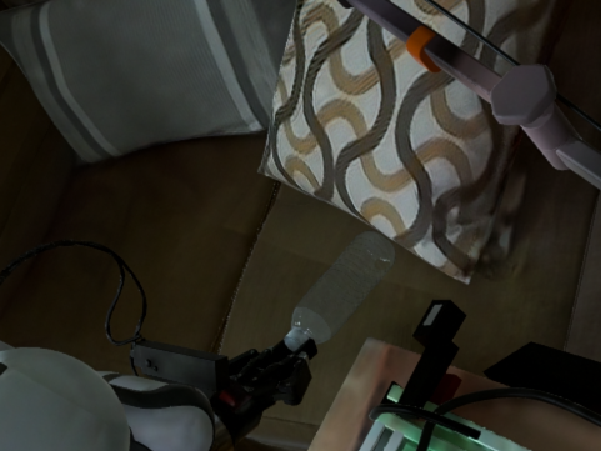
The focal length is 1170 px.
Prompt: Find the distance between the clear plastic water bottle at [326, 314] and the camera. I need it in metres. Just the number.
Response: 1.44

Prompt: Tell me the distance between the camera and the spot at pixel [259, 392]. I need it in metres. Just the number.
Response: 1.36

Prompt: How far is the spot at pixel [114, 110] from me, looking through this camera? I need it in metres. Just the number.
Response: 2.01

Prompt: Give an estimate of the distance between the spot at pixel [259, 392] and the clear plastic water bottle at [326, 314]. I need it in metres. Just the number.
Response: 0.14

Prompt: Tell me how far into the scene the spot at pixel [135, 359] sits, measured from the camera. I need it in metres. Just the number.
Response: 1.37

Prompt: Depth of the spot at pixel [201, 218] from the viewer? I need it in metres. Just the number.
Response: 1.84

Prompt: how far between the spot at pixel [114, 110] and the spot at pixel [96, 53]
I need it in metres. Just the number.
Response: 0.10

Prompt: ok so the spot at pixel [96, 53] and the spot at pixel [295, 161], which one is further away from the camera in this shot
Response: spot at pixel [96, 53]

